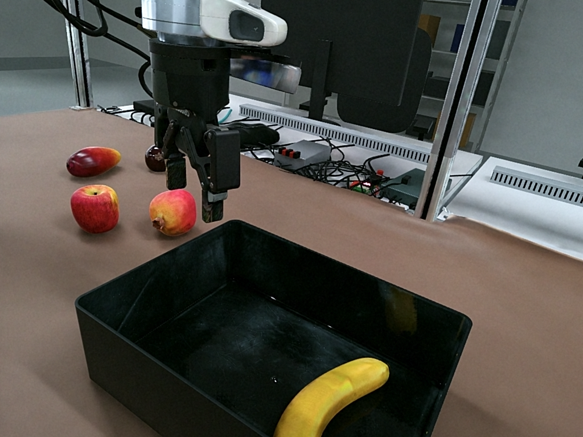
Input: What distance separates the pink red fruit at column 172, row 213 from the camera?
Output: 661 mm from the camera.
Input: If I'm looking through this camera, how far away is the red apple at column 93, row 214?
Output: Roughly 649 mm.
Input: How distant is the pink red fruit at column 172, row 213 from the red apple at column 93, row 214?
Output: About 123 mm apart.
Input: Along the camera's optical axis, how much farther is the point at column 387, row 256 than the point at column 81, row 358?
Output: About 270 mm further away.
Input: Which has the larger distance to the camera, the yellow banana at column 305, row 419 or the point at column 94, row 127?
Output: The point at column 94, row 127 is more distant.
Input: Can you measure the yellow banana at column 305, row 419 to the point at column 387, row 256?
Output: roughly 403 mm
